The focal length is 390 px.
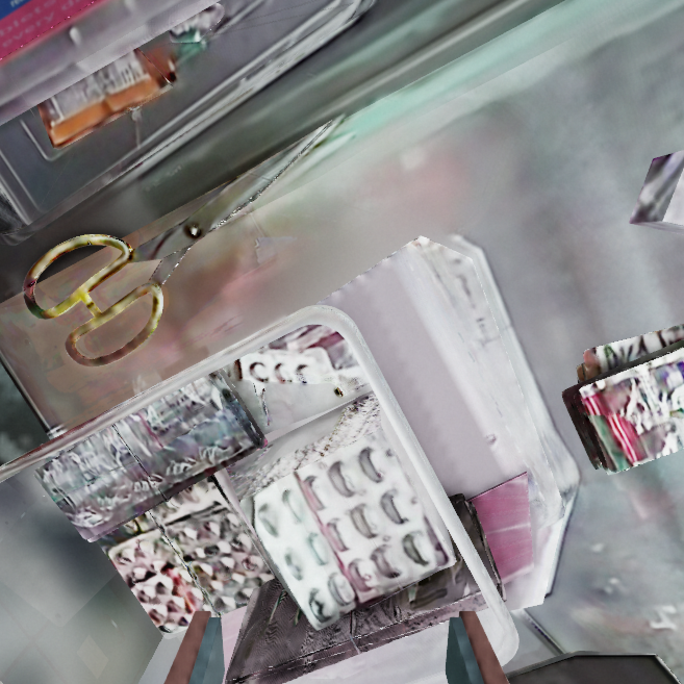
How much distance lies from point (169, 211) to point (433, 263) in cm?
14.9

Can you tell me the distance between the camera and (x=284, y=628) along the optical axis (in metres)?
0.209

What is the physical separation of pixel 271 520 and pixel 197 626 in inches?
3.11

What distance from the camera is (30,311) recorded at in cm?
23.0

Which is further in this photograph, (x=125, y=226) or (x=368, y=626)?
(x=125, y=226)

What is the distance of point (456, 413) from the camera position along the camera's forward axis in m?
0.225

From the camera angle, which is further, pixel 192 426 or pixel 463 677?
pixel 192 426

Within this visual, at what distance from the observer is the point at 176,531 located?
24.0 cm

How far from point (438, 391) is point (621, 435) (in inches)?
3.67

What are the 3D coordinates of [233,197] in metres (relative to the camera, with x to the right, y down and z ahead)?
(-0.058, -0.078, 0.206)

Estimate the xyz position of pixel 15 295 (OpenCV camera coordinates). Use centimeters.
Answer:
(-20.1, -2.9, 23.3)

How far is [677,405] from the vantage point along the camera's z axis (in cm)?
20.6

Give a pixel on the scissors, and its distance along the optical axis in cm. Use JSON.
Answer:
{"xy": [243, 196], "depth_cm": 20.5}

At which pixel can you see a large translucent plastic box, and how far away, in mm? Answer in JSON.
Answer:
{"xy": [34, 649], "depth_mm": 200}

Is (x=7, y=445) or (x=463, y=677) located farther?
(x=7, y=445)

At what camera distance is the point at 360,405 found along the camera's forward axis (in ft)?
0.683

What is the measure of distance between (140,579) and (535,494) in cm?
24.6

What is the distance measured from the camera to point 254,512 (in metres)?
0.183

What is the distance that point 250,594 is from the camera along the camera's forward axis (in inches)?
9.79
